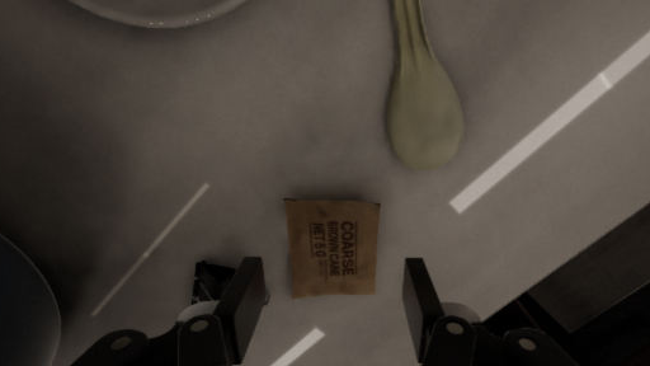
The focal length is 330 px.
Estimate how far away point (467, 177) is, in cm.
16.7
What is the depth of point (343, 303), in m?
0.20
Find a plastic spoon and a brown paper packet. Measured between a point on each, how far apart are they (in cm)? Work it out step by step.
Plastic spoon: at (438, 132), depth ≈ 14.9 cm
Brown paper packet: at (331, 256), depth ≈ 17.7 cm
Difference across the image ≈ 7.7 cm
Depth difference = 17.7 − 14.9 = 2.8 cm
Straight-line distance = √(difference across the image² + depth difference²) = √(7.7² + 2.8²) = 8.2 cm
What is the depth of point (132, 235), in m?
0.18
